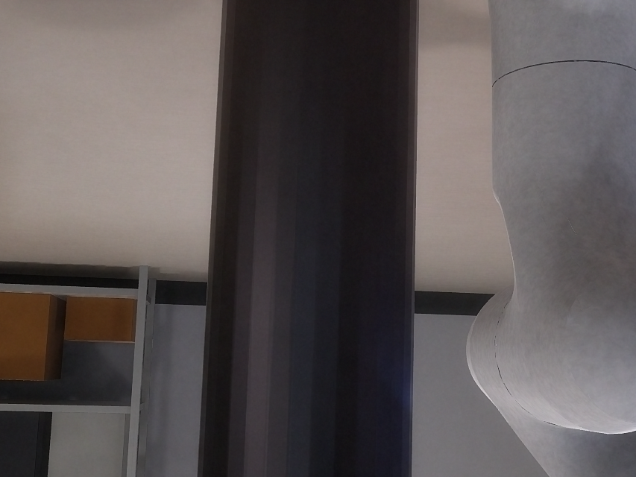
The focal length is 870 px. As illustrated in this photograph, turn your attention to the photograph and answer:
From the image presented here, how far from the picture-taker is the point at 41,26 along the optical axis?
0.957 meters

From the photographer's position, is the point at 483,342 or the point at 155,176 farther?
the point at 155,176

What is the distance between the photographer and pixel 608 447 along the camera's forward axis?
23.96 inches

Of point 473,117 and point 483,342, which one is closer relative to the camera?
point 483,342

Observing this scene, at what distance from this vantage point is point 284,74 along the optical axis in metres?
0.076

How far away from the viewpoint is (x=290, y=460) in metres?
0.071

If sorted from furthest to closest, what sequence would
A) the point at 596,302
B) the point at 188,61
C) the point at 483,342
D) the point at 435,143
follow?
the point at 435,143
the point at 188,61
the point at 483,342
the point at 596,302

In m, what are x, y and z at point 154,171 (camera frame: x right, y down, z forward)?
(-0.308, -0.126, 1.647)

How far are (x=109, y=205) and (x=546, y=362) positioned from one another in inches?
63.63

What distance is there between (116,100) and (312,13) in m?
1.185

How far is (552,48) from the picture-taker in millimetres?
593

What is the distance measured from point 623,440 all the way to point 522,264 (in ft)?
0.517

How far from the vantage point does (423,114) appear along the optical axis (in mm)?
1227

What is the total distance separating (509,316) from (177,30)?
544 mm

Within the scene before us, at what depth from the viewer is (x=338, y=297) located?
73mm

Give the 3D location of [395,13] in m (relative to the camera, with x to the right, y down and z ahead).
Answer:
(0.007, -0.021, 0.080)

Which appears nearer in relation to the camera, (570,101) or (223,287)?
(223,287)

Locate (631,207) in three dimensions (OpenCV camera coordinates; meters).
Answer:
(0.205, -0.020, 0.561)

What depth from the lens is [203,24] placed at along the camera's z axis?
36.83 inches

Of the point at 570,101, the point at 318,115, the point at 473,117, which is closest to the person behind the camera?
the point at 318,115

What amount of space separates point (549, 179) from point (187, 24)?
1.652 ft

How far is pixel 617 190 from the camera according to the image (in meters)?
0.565
